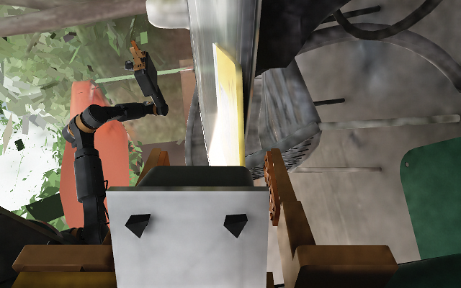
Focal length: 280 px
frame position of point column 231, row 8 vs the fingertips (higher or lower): Higher
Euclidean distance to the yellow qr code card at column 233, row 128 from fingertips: 1.8 centimeters
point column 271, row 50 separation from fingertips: 6.5 centimeters
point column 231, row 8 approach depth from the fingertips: 3.4 centimeters
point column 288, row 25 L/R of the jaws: Right
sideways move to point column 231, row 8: Right by 0.8 centimeters
